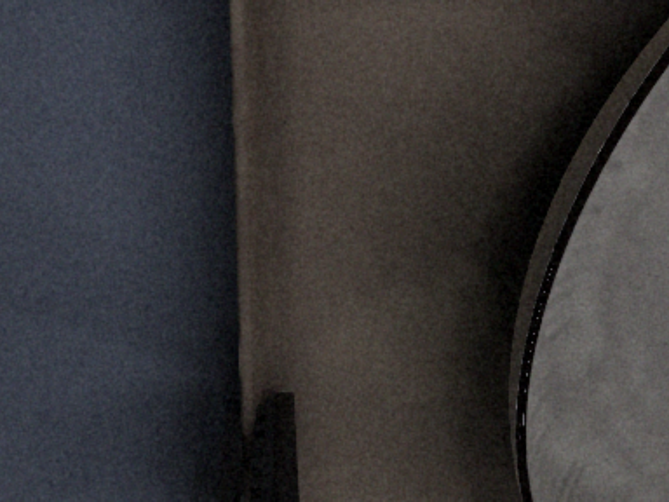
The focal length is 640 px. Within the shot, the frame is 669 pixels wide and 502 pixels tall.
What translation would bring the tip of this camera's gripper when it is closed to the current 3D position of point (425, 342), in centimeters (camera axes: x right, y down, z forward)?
(3.6, -1.4, 1.1)

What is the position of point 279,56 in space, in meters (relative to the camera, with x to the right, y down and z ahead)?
(-0.009, -0.033, 0.109)

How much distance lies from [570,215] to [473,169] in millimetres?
32

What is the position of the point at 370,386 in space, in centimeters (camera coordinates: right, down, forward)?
(0.8, 2.9, 13.9)

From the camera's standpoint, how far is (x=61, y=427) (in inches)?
5.44

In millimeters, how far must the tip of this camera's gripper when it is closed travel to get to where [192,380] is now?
21

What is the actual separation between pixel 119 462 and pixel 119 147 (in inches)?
2.88

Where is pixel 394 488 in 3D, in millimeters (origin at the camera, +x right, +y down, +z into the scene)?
(14, 56, 152)

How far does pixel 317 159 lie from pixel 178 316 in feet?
0.153

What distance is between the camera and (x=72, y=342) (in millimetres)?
132

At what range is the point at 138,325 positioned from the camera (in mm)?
134

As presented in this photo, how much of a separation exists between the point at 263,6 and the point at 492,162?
53mm

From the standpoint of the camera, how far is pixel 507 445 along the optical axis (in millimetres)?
156

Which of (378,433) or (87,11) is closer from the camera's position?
(87,11)

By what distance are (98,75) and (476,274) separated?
0.084m

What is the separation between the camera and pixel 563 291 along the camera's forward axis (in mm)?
119

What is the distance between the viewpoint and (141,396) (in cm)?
14.0

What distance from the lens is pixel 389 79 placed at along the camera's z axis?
116 millimetres

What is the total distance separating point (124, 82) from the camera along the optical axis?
0.116 meters

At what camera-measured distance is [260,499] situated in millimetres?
108

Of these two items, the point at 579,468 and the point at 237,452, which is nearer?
the point at 237,452

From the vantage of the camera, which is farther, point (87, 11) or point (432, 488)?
point (432, 488)

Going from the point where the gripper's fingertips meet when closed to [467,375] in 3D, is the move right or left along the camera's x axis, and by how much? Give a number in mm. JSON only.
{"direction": "right", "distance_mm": 46}

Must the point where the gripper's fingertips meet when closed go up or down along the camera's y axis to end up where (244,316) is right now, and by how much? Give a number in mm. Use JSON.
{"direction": "up", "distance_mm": 22}

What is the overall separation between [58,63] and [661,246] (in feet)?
0.399
